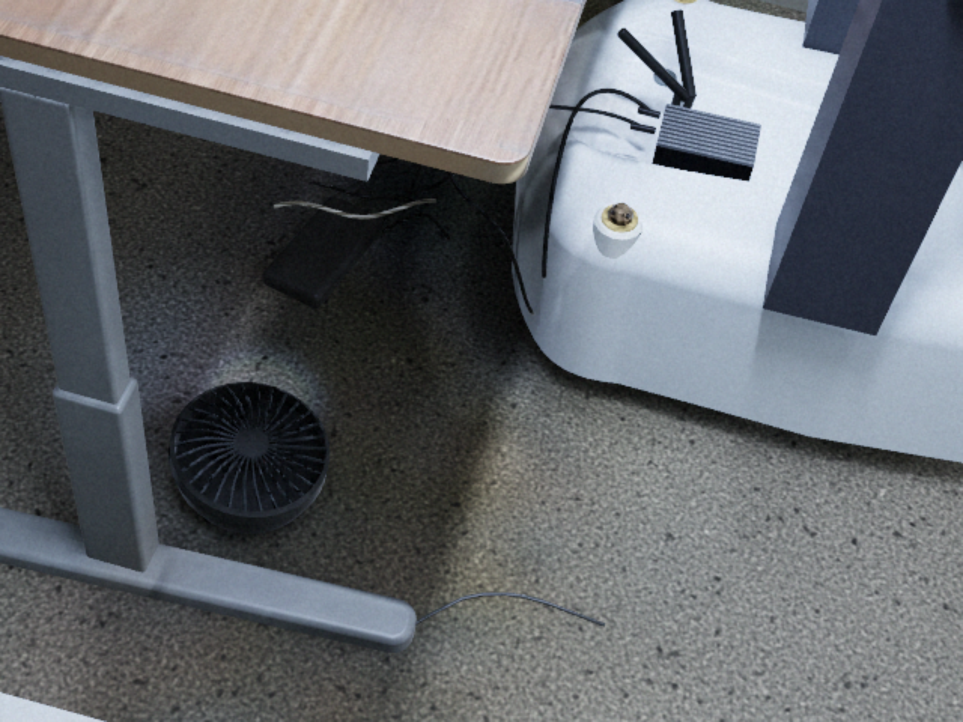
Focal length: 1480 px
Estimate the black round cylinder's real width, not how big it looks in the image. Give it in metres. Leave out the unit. 0.21
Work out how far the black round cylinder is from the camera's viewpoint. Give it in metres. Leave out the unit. 1.91
